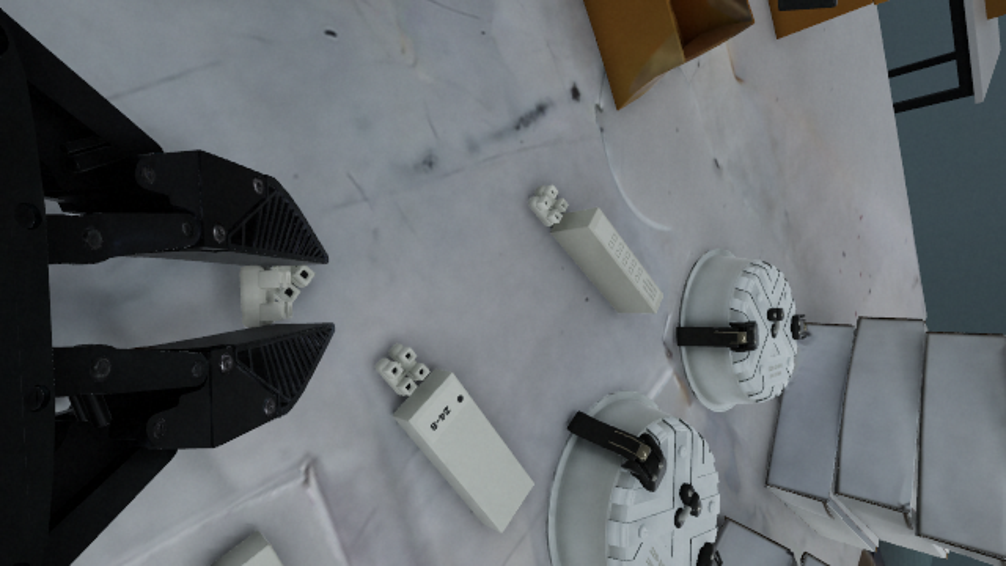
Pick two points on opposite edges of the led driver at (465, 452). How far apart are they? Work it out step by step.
True span: about 3.7 cm
Endpoints: (441, 473), (494, 429)
Span in the image = sqrt((494 - 441)^2 + (473 - 429)^2) = 69 px
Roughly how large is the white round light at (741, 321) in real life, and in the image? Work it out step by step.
True span: about 15.3 cm
Endpoints: (715, 411), (760, 259)
Span in the image = sqrt((760 - 715)^2 + (411 - 259)^2) = 159 px
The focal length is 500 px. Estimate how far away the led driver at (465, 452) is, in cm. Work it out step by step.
Depth = focal length * true span / span in the image = 500 * 3.7 / 69 = 26.8 cm
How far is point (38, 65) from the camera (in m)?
0.09
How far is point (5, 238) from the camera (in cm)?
6.3
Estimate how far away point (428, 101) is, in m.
0.28
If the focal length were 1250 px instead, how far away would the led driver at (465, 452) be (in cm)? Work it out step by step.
Depth = focal length * true span / span in the image = 1250 * 3.7 / 69 = 67.0 cm
